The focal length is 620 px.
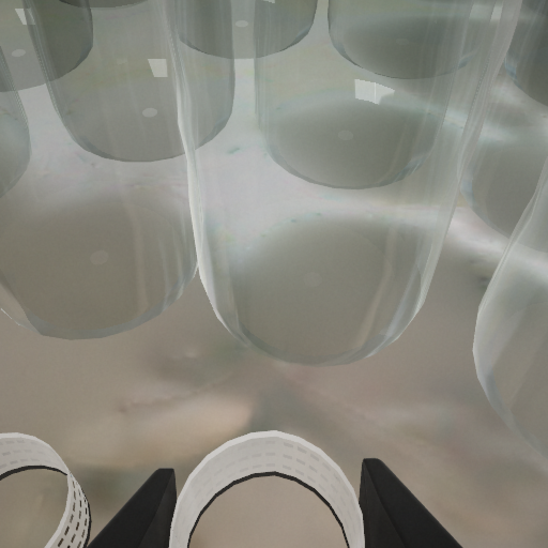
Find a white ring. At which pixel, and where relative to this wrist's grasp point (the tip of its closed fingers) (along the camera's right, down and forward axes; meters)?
(230, 470), offset (-0.007, -0.003, 0.004)

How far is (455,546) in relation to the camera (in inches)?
3.00

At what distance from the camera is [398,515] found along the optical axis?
0.08 metres

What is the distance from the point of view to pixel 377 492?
0.09m

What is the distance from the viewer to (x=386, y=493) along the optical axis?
9.1cm

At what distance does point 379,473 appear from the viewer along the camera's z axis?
0.10m

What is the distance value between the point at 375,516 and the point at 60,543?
0.244 feet

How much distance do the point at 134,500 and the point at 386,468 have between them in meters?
0.04

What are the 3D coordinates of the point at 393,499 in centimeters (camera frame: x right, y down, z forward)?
(1.7, 3.3, 8.9)

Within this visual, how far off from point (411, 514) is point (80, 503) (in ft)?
0.29

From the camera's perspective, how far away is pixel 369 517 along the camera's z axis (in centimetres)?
9.9

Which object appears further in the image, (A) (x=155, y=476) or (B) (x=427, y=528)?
(A) (x=155, y=476)

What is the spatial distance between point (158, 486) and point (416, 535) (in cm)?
4.2

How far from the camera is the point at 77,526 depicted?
139 mm

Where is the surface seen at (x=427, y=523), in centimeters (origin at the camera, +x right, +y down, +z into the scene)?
(2.0, 3.3, 8.2)

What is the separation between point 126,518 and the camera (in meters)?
0.09
